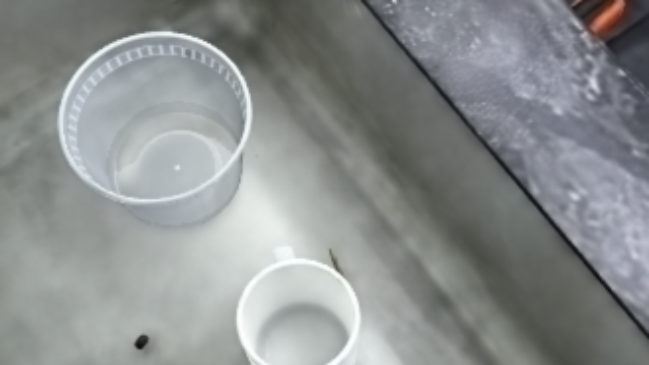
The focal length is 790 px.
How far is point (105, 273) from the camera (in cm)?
53.0
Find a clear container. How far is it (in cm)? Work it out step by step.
Location: (129, 81)
Edges: (78, 69), (240, 174)
Size in the image = sqrt((240 - 78)^2 + (174 - 69)^2) = 193 px
True size ≈ 11.8 cm
Distance = focal length * true size / size in the image = 790 * 11.8 / 193 = 48.3 cm
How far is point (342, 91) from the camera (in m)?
0.525
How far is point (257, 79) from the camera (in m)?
0.569
